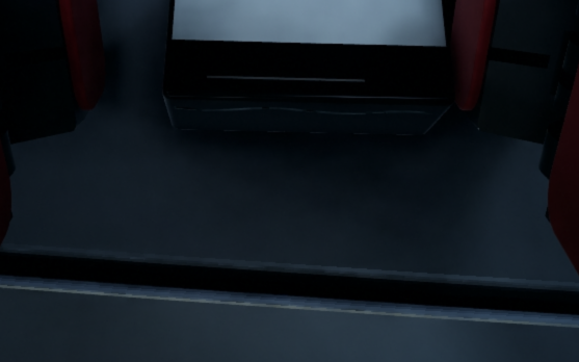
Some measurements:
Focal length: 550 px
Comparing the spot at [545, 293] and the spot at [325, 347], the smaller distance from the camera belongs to the spot at [545, 293].
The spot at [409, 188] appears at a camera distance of 6 in.
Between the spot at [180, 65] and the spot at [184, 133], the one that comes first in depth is the spot at [180, 65].
